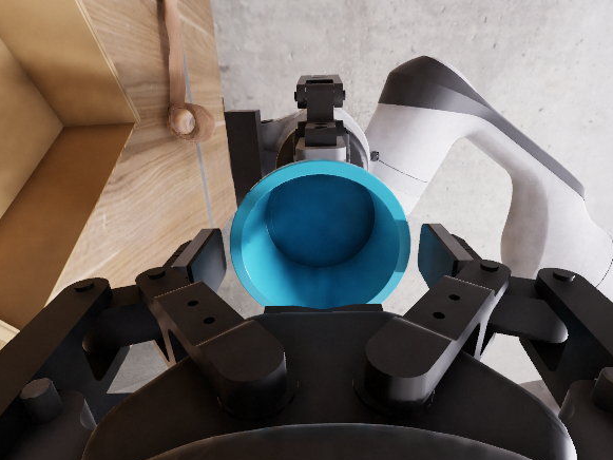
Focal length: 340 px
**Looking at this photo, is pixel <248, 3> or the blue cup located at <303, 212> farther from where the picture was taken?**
Pixel <248, 3>

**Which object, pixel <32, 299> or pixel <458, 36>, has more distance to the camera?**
Pixel <458, 36>

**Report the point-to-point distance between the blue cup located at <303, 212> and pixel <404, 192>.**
23.4 centimetres

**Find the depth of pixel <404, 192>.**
38.0 centimetres

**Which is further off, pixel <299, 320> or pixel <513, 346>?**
Pixel <513, 346>

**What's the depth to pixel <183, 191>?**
56.7 centimetres

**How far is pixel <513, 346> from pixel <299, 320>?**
123.2 centimetres

